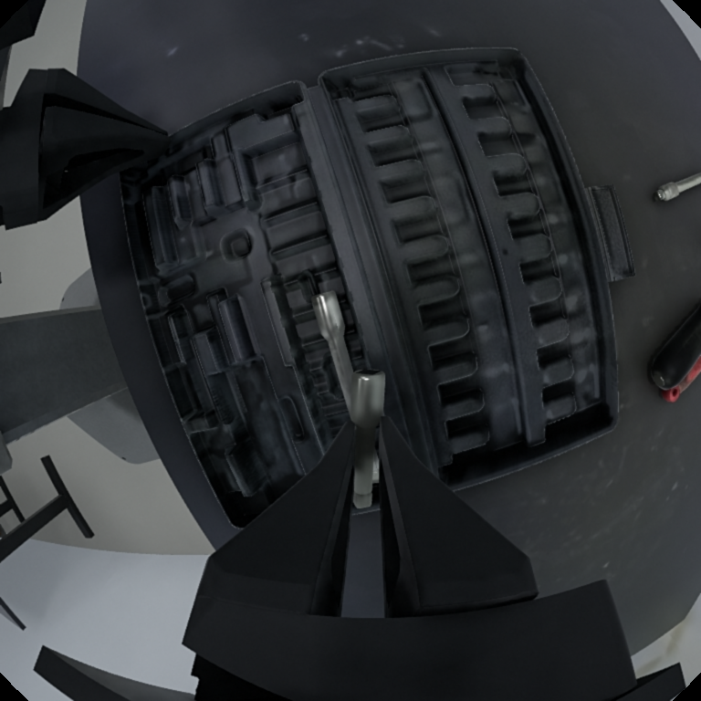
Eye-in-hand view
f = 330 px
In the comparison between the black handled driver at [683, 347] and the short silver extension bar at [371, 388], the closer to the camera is the short silver extension bar.
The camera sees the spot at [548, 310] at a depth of 5.9 inches.
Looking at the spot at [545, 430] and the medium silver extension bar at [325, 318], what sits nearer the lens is the medium silver extension bar at [325, 318].
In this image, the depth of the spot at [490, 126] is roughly 5.0 inches.
